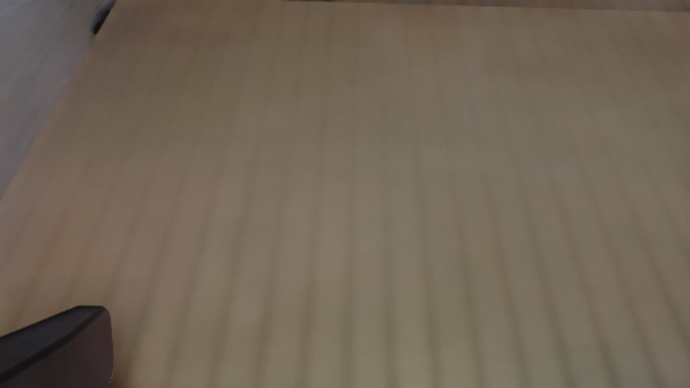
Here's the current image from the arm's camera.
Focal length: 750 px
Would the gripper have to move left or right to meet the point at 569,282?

right

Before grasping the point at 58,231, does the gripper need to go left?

yes

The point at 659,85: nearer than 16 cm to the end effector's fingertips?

yes

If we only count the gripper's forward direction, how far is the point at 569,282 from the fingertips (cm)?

2.4 cm

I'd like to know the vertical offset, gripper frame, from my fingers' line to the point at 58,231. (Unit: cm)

up 0.6 cm

